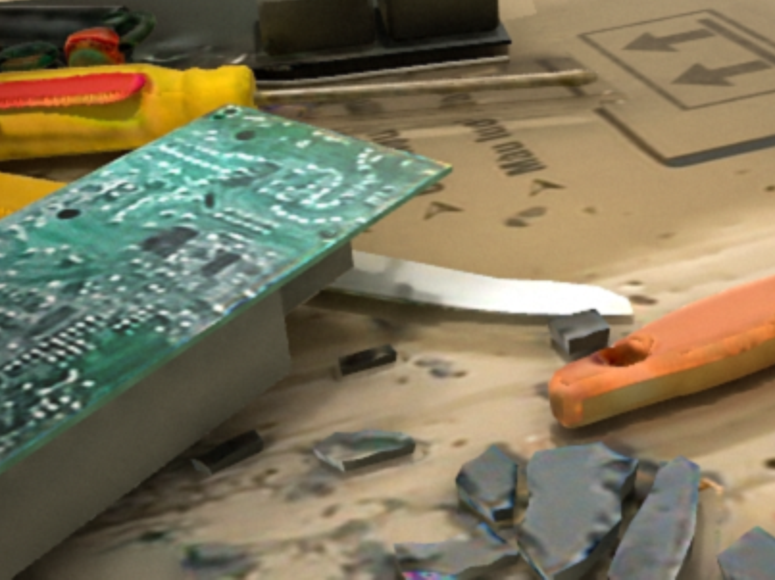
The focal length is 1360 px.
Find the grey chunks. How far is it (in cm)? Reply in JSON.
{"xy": [554, 550], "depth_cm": 22.9}
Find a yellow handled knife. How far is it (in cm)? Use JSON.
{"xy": [520, 296], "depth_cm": 30.9}
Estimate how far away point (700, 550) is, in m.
0.234
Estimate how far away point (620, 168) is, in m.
0.372
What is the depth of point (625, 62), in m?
0.442
